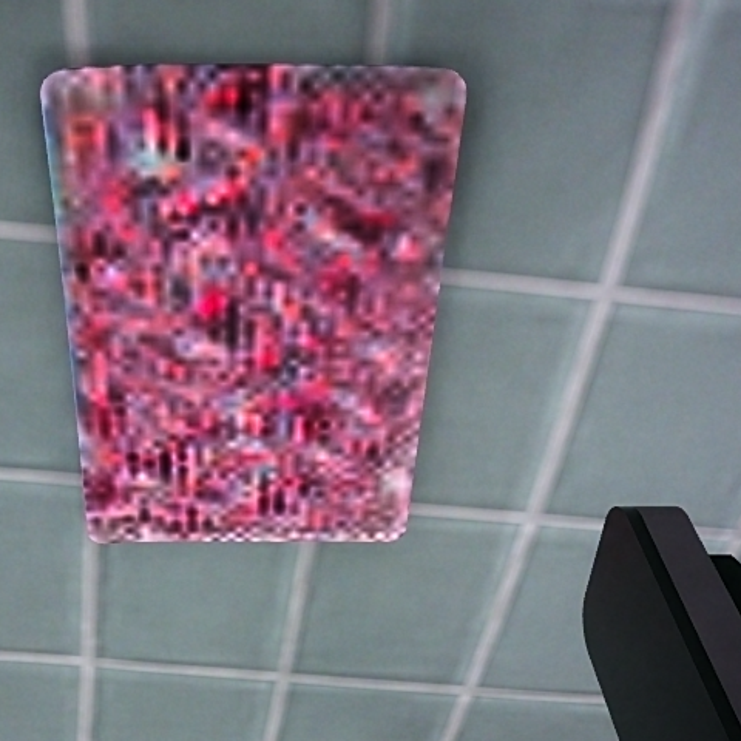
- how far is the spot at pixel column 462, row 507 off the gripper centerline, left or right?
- Right 3.8 cm.
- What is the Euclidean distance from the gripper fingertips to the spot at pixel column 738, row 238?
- 8.9 cm.
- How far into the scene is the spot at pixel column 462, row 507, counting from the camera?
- 18.7 cm.
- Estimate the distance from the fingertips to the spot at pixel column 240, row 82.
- 6.1 cm.
